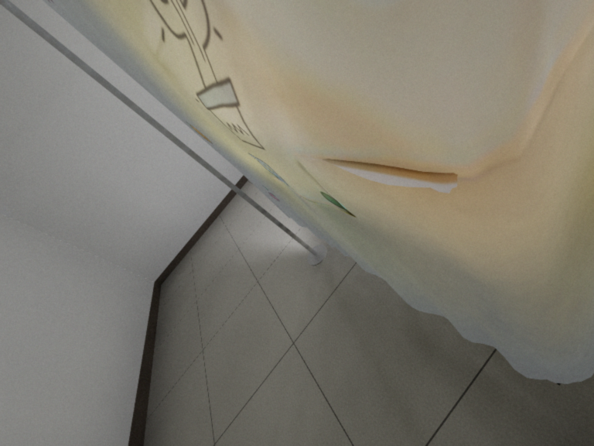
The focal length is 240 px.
viewer distance to pixel [313, 338]: 110 centimetres
nearer item, pixel [210, 307] vs pixel [493, 402]: pixel [493, 402]
far object pixel [260, 337] vs pixel [376, 407]: pixel [260, 337]
